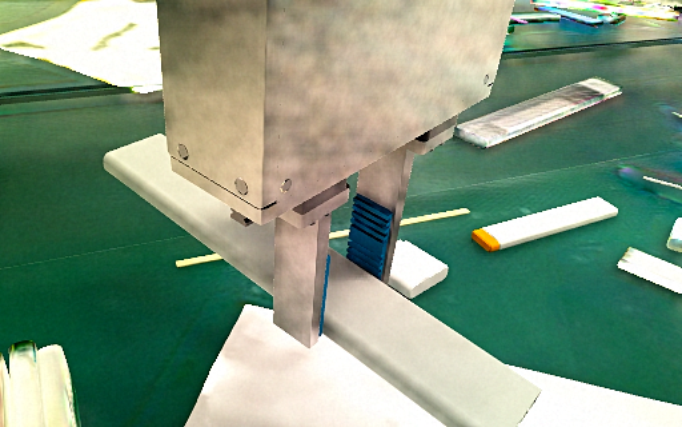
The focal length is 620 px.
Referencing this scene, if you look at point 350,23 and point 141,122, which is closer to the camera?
point 350,23

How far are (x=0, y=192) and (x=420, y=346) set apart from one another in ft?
1.313

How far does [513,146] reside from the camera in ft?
2.113

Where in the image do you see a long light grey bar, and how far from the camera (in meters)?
(404,342), 0.269 meters

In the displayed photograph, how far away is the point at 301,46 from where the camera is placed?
0.163 meters

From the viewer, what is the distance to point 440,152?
620 mm

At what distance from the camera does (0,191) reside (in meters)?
0.510

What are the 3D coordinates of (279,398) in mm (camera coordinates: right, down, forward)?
(-33, 100, 336)

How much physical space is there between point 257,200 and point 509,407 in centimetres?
14.1

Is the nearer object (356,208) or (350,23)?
(350,23)

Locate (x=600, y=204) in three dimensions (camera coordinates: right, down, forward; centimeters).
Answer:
(22.0, -0.7, 52.7)

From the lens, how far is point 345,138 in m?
0.200

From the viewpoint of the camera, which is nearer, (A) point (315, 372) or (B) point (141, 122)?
(A) point (315, 372)

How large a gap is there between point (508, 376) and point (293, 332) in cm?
9.4

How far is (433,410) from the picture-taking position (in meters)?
0.250

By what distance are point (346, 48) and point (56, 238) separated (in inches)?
14.08

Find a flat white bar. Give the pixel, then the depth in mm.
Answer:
(672, 280), 442 mm

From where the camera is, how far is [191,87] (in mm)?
179

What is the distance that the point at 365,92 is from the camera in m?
0.197
